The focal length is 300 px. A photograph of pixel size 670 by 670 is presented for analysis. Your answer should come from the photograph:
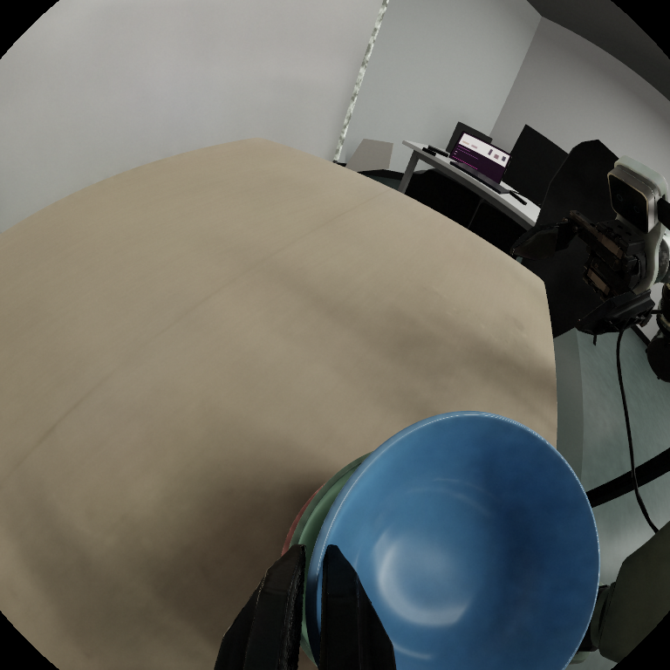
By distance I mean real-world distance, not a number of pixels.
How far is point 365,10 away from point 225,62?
33.31 inches

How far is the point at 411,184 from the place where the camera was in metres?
1.666

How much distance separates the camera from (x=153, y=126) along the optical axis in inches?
20.99

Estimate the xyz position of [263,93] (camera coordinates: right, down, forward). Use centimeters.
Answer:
(-24.5, -82.0, 76.5)

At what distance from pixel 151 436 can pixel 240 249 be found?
23.1 centimetres

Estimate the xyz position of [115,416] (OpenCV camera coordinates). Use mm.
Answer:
(-161, 60, 173)

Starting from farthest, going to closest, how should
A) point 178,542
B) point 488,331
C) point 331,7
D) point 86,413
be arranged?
point 331,7 > point 488,331 > point 86,413 > point 178,542

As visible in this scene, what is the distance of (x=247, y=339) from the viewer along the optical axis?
25.1cm

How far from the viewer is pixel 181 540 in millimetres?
138

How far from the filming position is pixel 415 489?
12.6 cm

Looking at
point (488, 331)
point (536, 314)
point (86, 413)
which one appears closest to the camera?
point (86, 413)

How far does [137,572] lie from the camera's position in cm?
11.3

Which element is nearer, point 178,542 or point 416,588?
point 416,588

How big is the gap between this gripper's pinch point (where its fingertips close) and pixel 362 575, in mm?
45

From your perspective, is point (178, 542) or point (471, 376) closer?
point (178, 542)

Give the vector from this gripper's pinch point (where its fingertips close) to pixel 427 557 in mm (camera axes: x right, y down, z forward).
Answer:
(49, 41, 32)

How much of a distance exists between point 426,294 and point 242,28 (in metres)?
0.918

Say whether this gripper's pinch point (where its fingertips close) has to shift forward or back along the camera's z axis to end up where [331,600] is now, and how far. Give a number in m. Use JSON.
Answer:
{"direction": "back", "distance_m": 0.030}

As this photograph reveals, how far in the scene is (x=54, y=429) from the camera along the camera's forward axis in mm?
146

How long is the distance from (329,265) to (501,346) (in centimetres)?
23.9

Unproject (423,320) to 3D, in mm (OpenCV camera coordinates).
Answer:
(100, -16, 329)

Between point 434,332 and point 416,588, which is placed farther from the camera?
point 434,332

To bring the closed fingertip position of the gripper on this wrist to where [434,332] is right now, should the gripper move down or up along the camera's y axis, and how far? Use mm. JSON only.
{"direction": "up", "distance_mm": 69}

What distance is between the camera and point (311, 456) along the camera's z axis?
20.0 cm

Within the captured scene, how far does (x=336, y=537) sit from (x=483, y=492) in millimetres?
83

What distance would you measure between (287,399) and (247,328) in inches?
3.05

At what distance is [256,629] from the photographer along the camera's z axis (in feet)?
0.128
